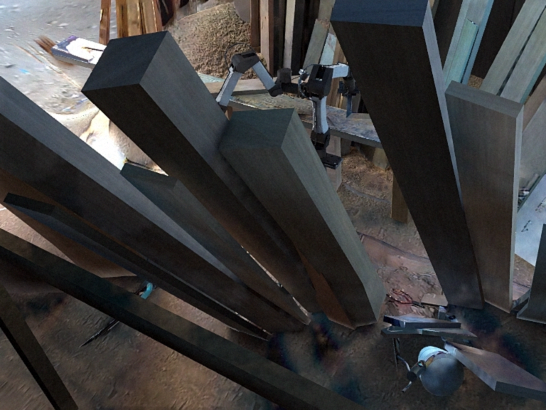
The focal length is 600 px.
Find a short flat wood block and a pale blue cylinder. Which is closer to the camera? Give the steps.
Short flat wood block: at (427, 297), depth ~ 293.5 cm
Pale blue cylinder: at (440, 365), depth ~ 224.4 cm
Comparison: 224.4 < 293.5
Answer: pale blue cylinder
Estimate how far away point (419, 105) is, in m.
1.282
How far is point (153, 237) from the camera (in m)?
1.919
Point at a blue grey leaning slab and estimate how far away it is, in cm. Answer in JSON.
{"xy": [480, 10], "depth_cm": 284.2}
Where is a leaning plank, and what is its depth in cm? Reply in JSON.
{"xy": [265, 147], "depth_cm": 136.0}
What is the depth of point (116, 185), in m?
1.714
